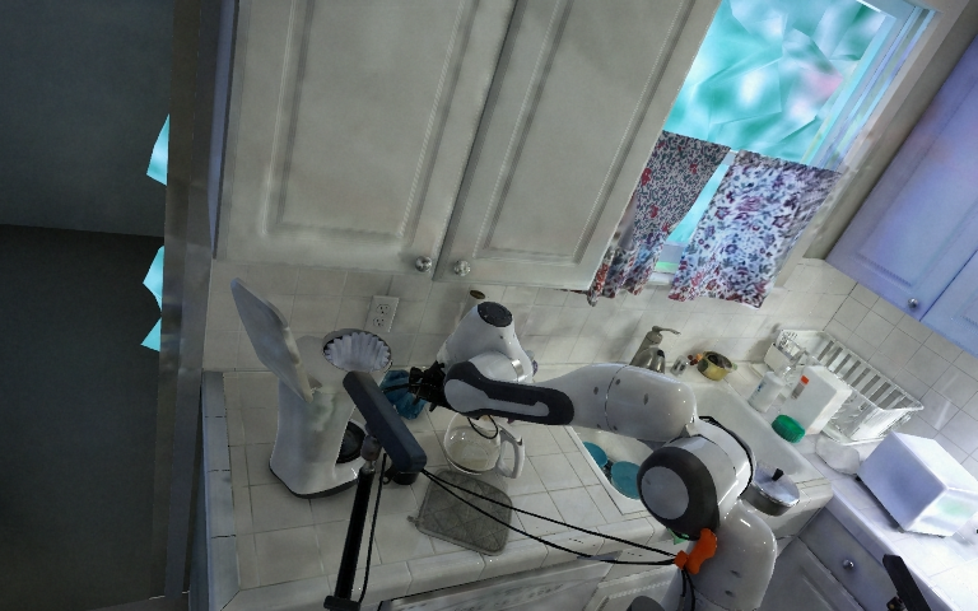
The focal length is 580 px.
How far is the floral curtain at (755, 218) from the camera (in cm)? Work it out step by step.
Actual size ≈ 47.7 cm
Opposite edges: (708, 296), (791, 161)
Size in pixels = sqrt((791 - 708)^2 + (296 - 161)^2) = 158 px
Depth = focal length * actual size / size in pixels = 580 * 47.7 / 158 = 175.1 cm
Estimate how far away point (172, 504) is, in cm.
159.5
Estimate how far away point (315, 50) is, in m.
0.82
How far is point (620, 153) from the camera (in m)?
1.12
